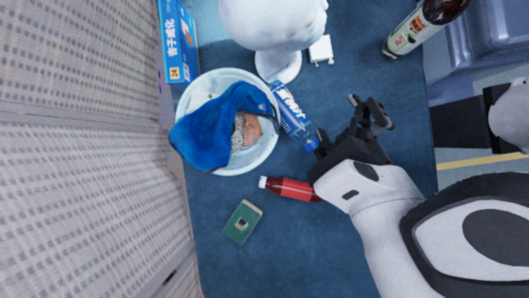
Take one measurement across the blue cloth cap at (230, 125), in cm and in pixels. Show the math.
Actual span ≈ 24.9 cm
Opposite edges: (182, 158), (268, 100)
Apparent span = √((268 - 182)² + (158 - 100)²) = 104 px
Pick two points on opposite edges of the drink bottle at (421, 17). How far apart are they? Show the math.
Actual span ≈ 6.2 cm
Opposite edges: (415, 8), (433, 34)
Apparent span = √((433 - 415)² + (34 - 8)²) = 32 px
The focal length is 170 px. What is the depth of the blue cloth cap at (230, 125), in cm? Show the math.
Depth = focal length · actual span / apparent span = 170 · 24.9 / 104 = 40.7 cm
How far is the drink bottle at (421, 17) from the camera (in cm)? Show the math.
Depth = focal length · actual span / apparent span = 170 · 6.2 / 32 = 32.9 cm
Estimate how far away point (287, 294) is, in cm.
49.7
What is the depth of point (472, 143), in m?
0.47
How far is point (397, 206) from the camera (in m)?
0.18
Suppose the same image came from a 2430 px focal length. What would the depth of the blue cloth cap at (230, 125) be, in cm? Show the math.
Depth = focal length · actual span / apparent span = 2430 · 24.9 / 104 = 581.8 cm
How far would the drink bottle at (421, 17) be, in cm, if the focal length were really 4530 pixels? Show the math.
Depth = focal length · actual span / apparent span = 4530 · 6.2 / 32 = 877.7 cm
